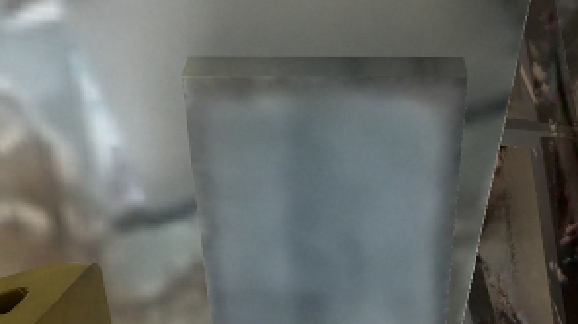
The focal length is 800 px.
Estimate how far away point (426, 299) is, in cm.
10.3
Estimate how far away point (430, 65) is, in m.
0.089
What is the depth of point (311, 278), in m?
0.101
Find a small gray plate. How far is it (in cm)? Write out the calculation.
Location: (291, 287)
Edge pixels: (199, 224), (454, 224)
Span in pixels = 454 - 199 = 255 px
Physical span ≈ 3.1 cm
Depth = focal length * physical span / span in pixels = 800 * 3.1 / 255 = 9.7 cm
